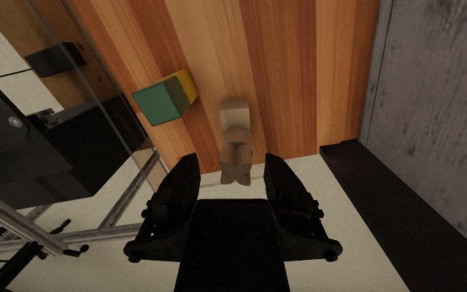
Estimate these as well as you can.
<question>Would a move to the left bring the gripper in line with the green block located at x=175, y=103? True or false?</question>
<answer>true</answer>
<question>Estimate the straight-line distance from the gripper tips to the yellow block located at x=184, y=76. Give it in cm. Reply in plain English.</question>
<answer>The straight-line distance between the gripper tips and the yellow block located at x=184, y=76 is 9.4 centimetres.</answer>
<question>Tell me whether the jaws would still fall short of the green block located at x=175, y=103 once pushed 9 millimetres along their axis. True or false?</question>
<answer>true</answer>
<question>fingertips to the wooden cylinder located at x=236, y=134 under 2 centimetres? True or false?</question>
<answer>false</answer>
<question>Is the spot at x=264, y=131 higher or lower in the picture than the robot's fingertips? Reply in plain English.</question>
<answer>The spot at x=264, y=131 is higher in the picture.</answer>
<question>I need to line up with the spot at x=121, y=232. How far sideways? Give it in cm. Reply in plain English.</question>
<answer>To line the gripper up with the spot at x=121, y=232, it needs to move 21.7 centimetres left.</answer>
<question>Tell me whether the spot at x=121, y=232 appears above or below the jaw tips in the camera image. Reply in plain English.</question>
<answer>The spot at x=121, y=232 appears below the jaw tips in the camera image.</answer>
